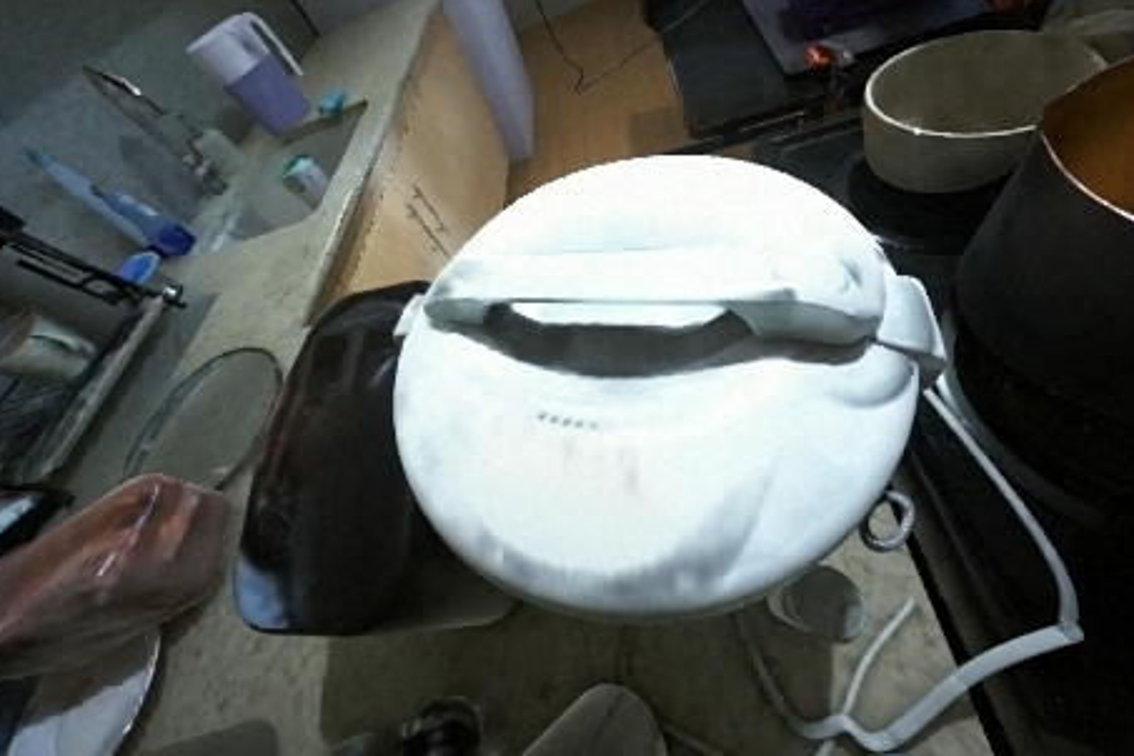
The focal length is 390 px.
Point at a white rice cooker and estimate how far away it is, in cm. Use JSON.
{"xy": [717, 301], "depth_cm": 14.7}
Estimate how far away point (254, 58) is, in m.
1.127
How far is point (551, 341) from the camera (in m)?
0.207
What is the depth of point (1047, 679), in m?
0.217
